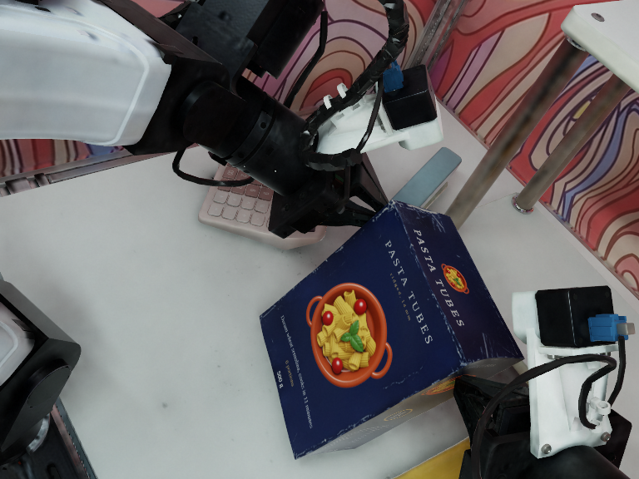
> In the actual world, the surface at 473,448 is how far from the blue pasta box @ 355,353? Measure in centimeters.
22.8
> how far away is the blue pasta box @ 355,353 from the camera in this shot
Measure in centimeters.
45.2
> How much is the distance from the surface at 30,274 to the surface at 66,402? Measure in centimeters.
13.7
> How far apart, point to point, are the surface at 124,226 and the surface at 332,199? Measure in centimeters.
31.3
> What distance is the surface at 66,402 from the camera at? Measure in centimeters.
48.0
> Find the distance between the surface at 391,432 and the camera. Measure in centimeters.
55.0
> I'd like to know the distance between the surface at 391,432 and the surface at 331,275. Measure in centimeters.
18.2
> Tell me: the surface at 332,199 or the surface at 331,275, which is nearer the camera?
surface at 332,199
